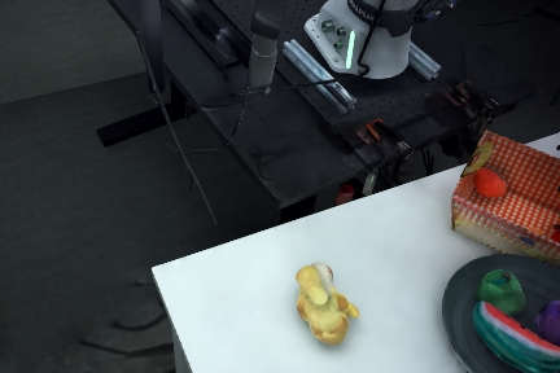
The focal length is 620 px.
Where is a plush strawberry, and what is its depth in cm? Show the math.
Pixel: (482, 181)
Edge pixels: (474, 174), (505, 190)
Apparent size = √((505 - 474)² + (190 - 174)²) = 35 px
True size ≈ 6.3 cm
Depth = focal length × true size / apparent size = 620 × 6.3 / 35 = 111.6 cm
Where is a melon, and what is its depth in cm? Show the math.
Pixel: (523, 356)
Edge pixels: (503, 360), (524, 326)
Apparent size = √((524 - 503)² + (360 - 326)²) = 40 px
True size ≈ 5.7 cm
Depth = focal length × true size / apparent size = 620 × 5.7 / 40 = 88.3 cm
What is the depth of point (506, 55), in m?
2.589
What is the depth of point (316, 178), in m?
1.094
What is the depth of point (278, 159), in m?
1.119
